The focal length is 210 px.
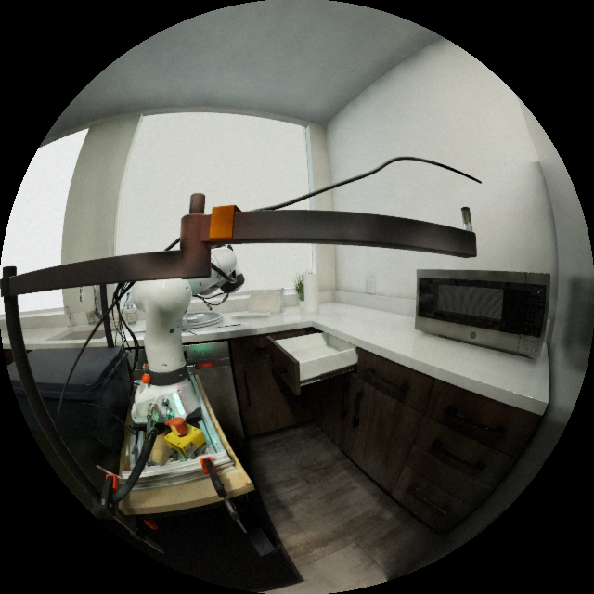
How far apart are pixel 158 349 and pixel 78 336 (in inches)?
52.00

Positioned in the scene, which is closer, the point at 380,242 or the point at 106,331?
the point at 380,242

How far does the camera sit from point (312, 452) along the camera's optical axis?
1092 millimetres

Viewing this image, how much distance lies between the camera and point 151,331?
0.40 metres

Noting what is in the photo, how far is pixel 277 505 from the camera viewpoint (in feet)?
2.21

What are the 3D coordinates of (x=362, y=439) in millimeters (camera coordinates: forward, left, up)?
(839, -334, -727)

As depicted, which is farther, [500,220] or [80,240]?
[80,240]

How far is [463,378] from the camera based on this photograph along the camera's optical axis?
16.43 inches

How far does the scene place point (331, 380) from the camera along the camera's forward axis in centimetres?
109.1

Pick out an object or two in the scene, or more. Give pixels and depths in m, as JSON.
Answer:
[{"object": "cabinet door", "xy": [389, 441], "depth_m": 0.674}, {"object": "open drawer", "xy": [321, 362], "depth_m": 0.837}, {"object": "microwave", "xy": [519, 315], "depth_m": 0.401}]

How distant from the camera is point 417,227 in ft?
0.52

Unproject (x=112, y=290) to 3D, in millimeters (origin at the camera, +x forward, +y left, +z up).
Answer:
(1177, 1470, 56)

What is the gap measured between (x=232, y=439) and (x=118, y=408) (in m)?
0.89

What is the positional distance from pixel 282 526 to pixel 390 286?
5.365 ft

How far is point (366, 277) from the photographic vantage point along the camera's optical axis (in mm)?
1619

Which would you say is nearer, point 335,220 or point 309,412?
point 335,220

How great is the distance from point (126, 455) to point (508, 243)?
5.325 feet

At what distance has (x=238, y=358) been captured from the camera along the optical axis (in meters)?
1.09
